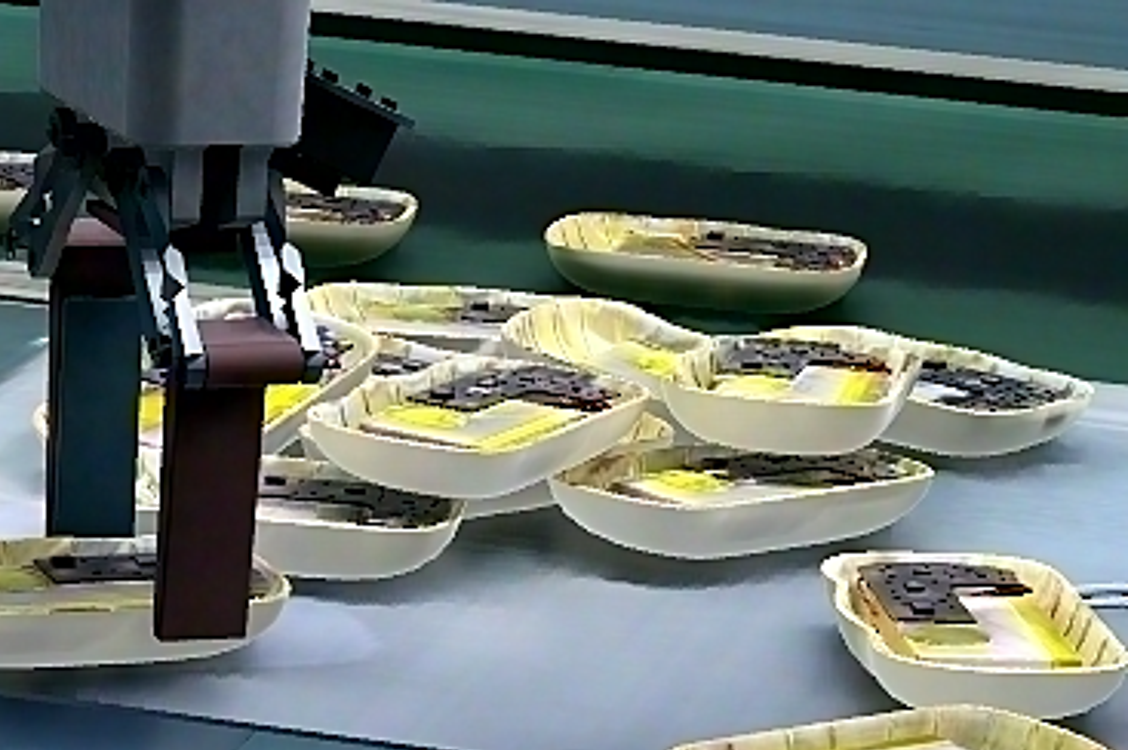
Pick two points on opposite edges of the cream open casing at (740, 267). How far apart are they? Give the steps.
Actual size ≈ 9.4 cm
Endpoints: (547, 250), (857, 278)
Size in the image = √((857 - 547)² + (278 - 250)²) = 311 px
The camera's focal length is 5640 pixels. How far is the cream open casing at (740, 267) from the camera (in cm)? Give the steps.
Distance from the camera = focal length × actual size / size in the image = 5640 × 9.4 / 311 = 170.5 cm
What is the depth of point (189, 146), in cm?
123.4
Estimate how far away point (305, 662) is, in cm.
130.2
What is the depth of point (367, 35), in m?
2.14
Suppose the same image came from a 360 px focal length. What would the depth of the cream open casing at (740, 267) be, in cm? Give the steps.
Distance from the camera = focal length × actual size / size in the image = 360 × 9.4 / 311 = 10.9 cm
